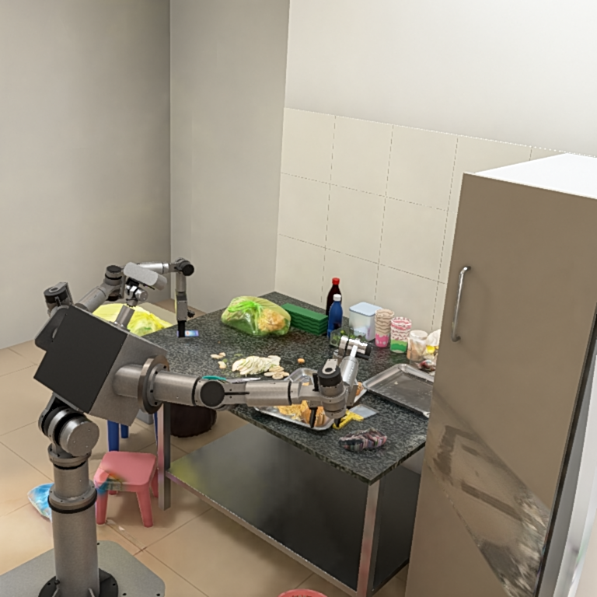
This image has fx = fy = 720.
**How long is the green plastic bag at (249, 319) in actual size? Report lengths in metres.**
0.28m

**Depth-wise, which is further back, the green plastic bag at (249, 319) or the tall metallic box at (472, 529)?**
the green plastic bag

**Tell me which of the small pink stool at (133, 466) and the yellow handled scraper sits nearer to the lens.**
the yellow handled scraper

